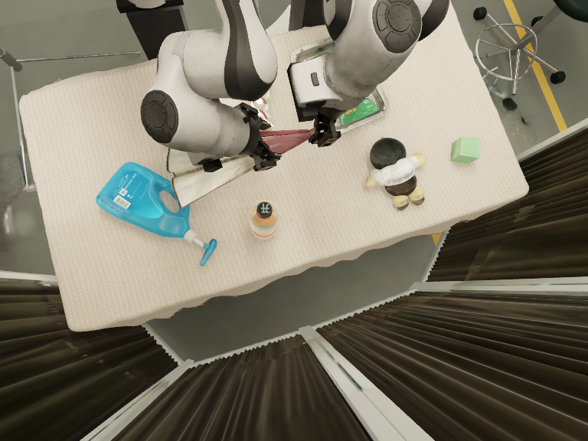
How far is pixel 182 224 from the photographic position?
0.883 m

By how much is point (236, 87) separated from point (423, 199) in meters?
0.620

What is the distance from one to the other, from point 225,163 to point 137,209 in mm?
235

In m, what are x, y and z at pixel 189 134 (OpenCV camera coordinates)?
(-0.148, -0.122, 0.537)

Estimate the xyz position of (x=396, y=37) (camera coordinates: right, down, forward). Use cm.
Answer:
(12.5, -22.2, 46.2)

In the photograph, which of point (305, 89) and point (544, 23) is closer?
point (305, 89)

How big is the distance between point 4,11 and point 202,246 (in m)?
1.713

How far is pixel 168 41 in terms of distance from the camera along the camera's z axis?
21.60 inches

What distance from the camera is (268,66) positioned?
0.526 meters

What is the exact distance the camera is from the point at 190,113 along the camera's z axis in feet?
1.728

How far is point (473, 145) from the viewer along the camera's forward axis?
0.975 m

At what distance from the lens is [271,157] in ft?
2.570

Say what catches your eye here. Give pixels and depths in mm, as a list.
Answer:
- blue detergent bottle [124,194]: 868 mm
- orange drink bottle [259,230]: 824 mm
- green cube [468,153]: 970 mm

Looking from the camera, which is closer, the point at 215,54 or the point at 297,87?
the point at 215,54

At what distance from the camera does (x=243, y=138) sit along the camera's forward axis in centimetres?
65.0

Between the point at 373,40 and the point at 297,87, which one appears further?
the point at 297,87

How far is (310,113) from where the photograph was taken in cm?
60.5

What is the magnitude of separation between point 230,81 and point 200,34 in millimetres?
84
